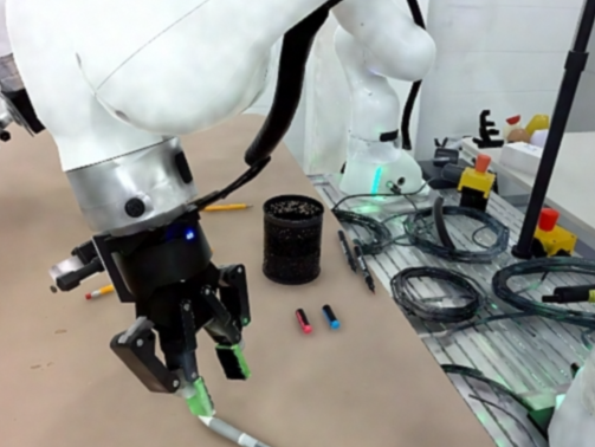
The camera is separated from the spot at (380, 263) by 41.8 in.
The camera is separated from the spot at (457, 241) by 45.3 in.
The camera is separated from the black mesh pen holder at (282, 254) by 28.0 in.
